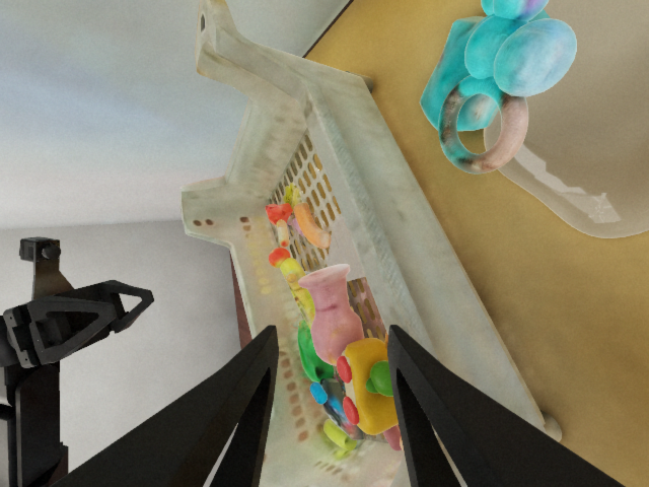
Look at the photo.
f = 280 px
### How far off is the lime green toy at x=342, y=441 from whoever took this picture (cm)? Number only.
30.8

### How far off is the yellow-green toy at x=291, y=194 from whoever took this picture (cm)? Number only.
37.6

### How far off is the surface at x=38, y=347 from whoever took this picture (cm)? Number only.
28.9

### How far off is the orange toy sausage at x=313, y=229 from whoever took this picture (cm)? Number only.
32.5

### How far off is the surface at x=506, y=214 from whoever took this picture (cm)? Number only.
19.9

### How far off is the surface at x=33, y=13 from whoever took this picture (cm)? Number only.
28.0

